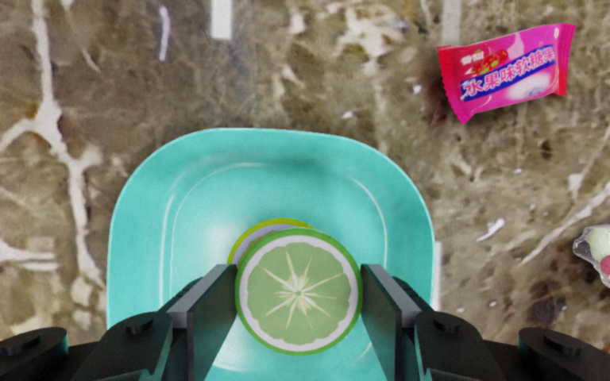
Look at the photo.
lens-to-pink wrapped candy seen at (502, 78) distance (cm) ... 10.3
lens-to-point (53, 273) distance (cm) ... 12.2
lens-to-point (188, 19) distance (cm) ... 11.5
lens-to-green citrus slice seen at (310, 286) distance (cm) ... 9.2
